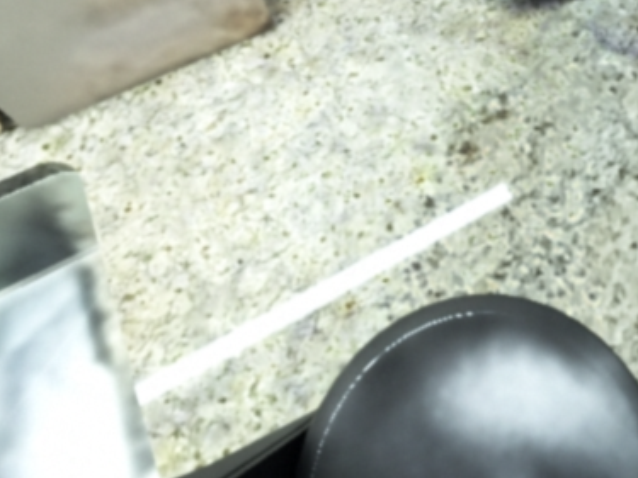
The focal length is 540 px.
### Checking: how far is point 67,473 from point 184,22 in cm?
42.6 centimeters

### Could you check if point 560,19 is closer to the camera than 90 centimeters?
yes

### Estimate the camera's range to point 184,22. (in cm)
54.2 centimeters

